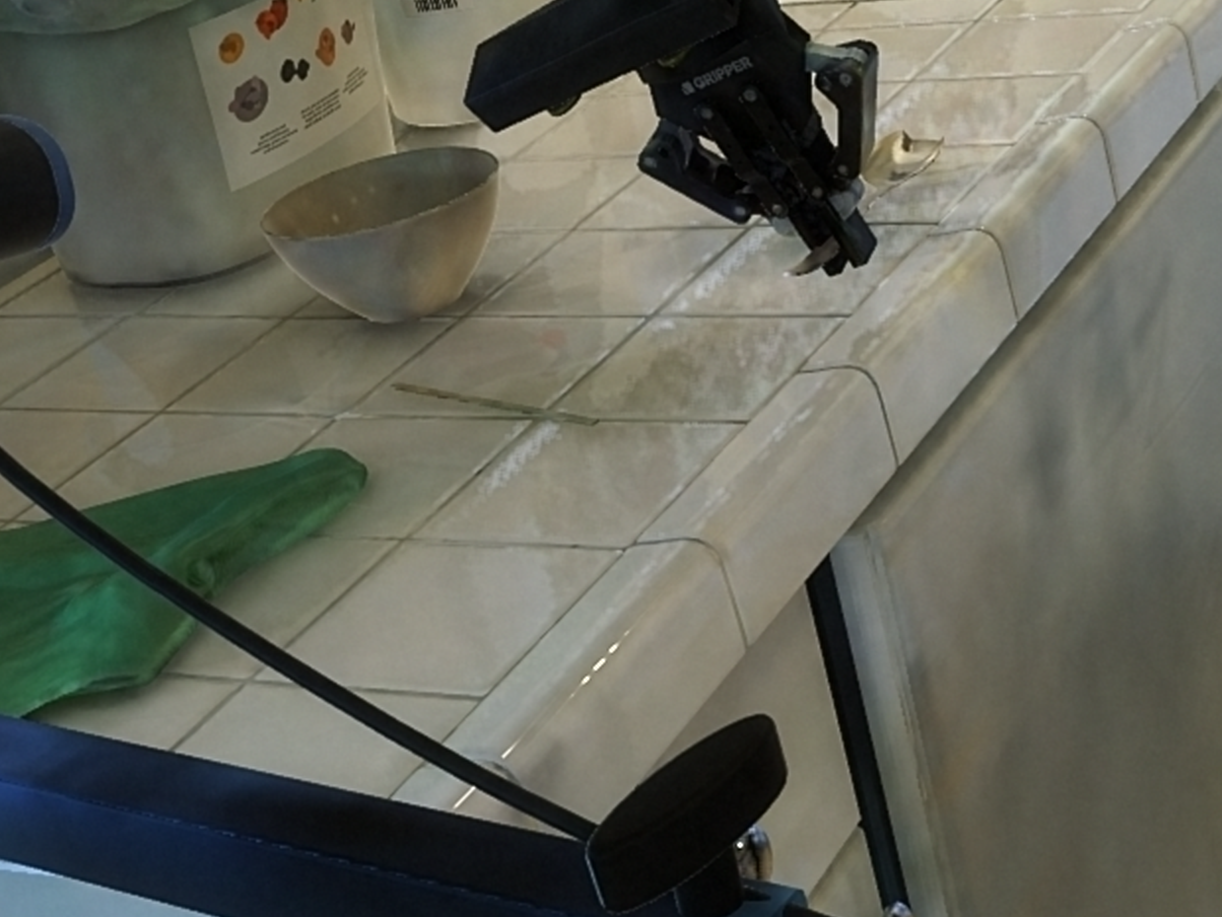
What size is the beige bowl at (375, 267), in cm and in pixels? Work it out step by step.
Real size ≈ 10.8 cm
Edge pixels: (287, 265), (496, 212)
Size in pixels = √((496 - 287)² + (265 - 212)²) = 216 px
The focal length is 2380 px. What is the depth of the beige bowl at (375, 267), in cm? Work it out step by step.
Distance = focal length · real size / size in pixels = 2380 · 10.8 / 216 = 119.0 cm
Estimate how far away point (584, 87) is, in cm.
100.2
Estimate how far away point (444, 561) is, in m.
0.990
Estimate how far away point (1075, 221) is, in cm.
128.7
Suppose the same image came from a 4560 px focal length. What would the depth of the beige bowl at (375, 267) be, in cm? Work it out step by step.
Distance = focal length · real size / size in pixels = 4560 · 10.8 / 216 = 228.0 cm
